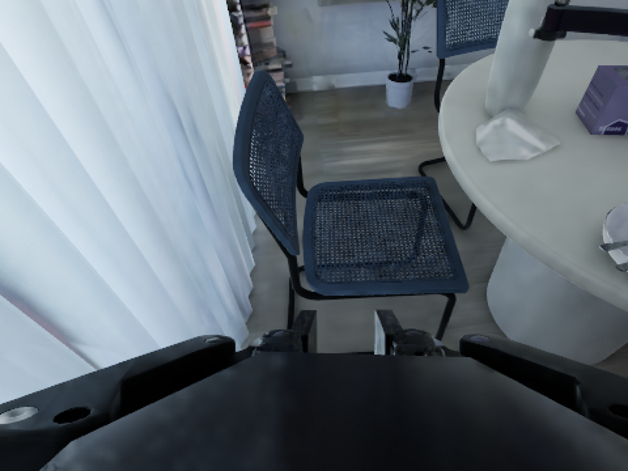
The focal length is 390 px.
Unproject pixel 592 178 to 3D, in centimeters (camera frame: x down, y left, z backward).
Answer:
(-12.2, -59.9, -78.7)

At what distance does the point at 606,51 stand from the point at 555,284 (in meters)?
0.784

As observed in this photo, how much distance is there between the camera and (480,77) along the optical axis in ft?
3.603

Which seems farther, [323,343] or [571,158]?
[323,343]

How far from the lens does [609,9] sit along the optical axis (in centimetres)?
39.9

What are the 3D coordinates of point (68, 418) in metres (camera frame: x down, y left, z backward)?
(0.033, 0.044, -0.074)

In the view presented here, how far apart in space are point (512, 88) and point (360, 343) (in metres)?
0.962

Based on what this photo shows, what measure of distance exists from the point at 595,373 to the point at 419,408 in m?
0.084

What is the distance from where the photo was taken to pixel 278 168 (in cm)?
96.0

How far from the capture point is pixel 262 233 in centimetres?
181.5

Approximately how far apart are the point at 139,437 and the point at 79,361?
22.01 inches

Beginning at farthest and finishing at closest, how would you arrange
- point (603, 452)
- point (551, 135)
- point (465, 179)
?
point (551, 135)
point (465, 179)
point (603, 452)

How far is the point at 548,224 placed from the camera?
2.327ft

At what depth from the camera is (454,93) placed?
1046 millimetres

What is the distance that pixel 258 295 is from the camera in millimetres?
1589

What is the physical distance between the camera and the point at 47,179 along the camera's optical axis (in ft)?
1.557

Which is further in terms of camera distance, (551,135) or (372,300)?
(372,300)

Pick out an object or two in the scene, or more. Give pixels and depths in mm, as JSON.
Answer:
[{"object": "silver fork", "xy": [623, 266], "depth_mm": 556}, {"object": "chair", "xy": [250, 109], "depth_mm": 905}, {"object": "white napkin", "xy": [500, 143], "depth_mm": 859}]
